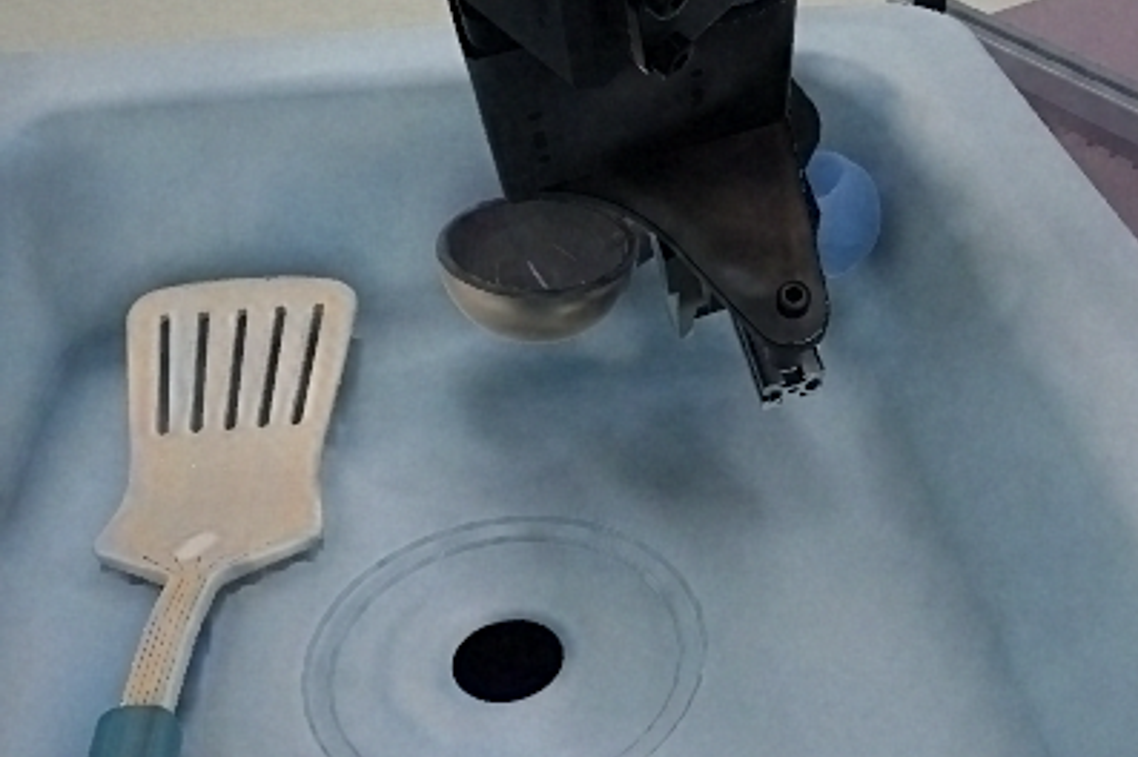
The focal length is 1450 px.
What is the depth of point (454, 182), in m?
0.310
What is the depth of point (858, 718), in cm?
23.3
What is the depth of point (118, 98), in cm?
28.8
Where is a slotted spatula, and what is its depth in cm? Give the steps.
Pixel: (256, 511)
Endpoints: (109, 519), (306, 548)
Size in pixels = √((306 − 109)² + (548 − 519)²) = 199 px
Real size ≈ 3.8 cm
Distance = focal length × real size ÷ size in pixels = 1450 × 3.8 ÷ 199 = 27.7 cm
